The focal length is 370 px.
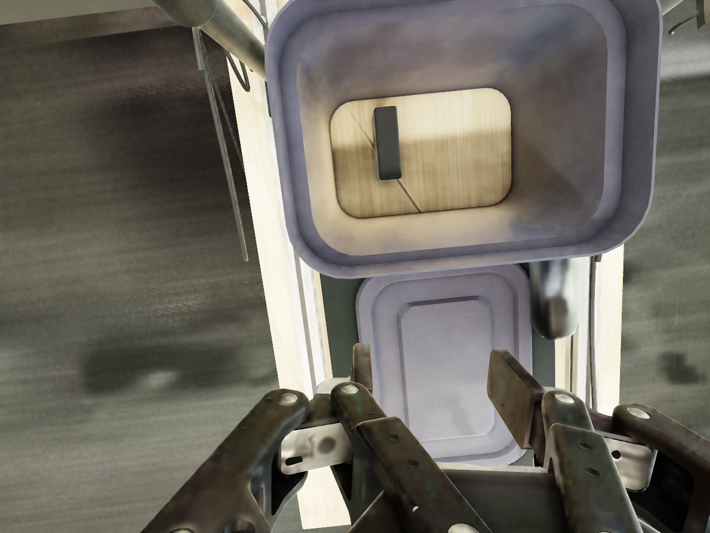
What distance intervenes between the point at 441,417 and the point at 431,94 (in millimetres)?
533

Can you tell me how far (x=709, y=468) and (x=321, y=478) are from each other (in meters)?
0.720

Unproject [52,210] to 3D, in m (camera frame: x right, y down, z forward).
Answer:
(-1.072, -0.200, 1.311)

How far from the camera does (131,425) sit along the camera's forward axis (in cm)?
148.4

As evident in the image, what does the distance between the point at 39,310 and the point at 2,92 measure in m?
0.760

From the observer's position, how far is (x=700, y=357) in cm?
145.8

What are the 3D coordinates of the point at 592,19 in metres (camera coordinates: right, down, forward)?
(0.248, -0.258, 0.387)

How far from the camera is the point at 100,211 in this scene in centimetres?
131.4

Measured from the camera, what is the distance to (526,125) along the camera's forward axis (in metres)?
0.545

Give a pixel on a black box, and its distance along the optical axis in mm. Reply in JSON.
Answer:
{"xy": [389, 127], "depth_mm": 509}

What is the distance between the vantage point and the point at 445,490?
2.78 inches

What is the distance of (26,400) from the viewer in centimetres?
145.6

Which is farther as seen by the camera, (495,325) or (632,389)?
(632,389)

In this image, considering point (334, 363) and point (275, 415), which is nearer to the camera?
point (275, 415)

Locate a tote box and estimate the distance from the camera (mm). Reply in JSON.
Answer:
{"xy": [546, 59], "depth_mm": 467}

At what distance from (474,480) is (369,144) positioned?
55.7cm

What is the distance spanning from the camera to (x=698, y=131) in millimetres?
1287

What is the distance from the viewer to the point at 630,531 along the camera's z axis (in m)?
0.064
